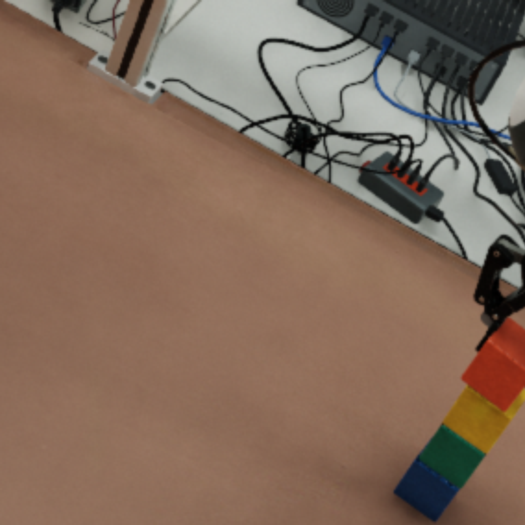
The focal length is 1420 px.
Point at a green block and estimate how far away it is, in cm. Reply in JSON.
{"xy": [451, 446], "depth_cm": 129.8}
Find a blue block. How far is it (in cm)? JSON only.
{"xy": [437, 488], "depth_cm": 132.6}
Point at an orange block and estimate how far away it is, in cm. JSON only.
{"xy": [505, 379], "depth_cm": 122.8}
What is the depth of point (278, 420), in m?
1.351
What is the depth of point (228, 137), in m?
1.634
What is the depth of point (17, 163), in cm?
144.0
